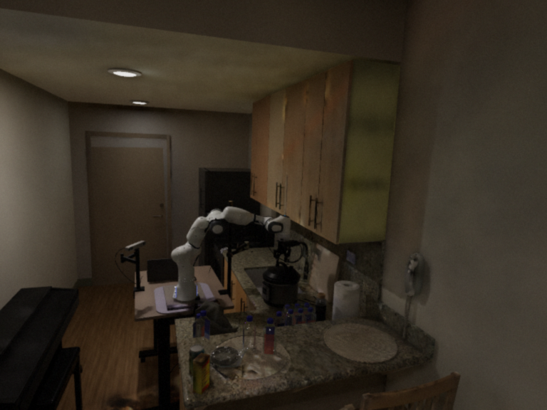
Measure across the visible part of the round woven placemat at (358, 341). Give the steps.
True size ≈ 37.6 cm
Opposite edges: (324, 335), (397, 350)
Size in the image = sqrt((397 - 324)^2 + (350 - 335)^2) = 75 px
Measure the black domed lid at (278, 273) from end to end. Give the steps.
True size ≈ 26.1 cm
Opposite edges: (262, 273), (298, 273)
Size in the image = 298 - 262 = 36 px
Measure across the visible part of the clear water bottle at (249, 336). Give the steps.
True size ≈ 15.4 cm
Opposite edges: (249, 321), (249, 352)
Size in the image = 352 - 321 = 31 px
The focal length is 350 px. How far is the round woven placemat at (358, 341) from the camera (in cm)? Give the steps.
Distance = focal length * true size / size in the image = 350 * 37.6 / 75 = 175.5 cm
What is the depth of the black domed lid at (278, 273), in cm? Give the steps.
Distance = focal length * true size / size in the image = 350 * 26.1 / 36 = 253.8 cm
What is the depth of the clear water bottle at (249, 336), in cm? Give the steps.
Distance = focal length * true size / size in the image = 350 * 15.4 / 31 = 173.9 cm
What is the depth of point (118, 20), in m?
1.490
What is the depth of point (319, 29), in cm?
176.7
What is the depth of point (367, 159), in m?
1.977
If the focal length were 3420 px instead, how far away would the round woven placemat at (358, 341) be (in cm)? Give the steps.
Distance = focal length * true size / size in the image = 3420 * 37.6 / 75 = 1714.6 cm
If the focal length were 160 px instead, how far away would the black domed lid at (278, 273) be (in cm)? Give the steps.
Distance = focal length * true size / size in the image = 160 * 26.1 / 36 = 116.0 cm
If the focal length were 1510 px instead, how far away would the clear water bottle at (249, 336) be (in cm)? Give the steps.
Distance = focal length * true size / size in the image = 1510 * 15.4 / 31 = 750.1 cm
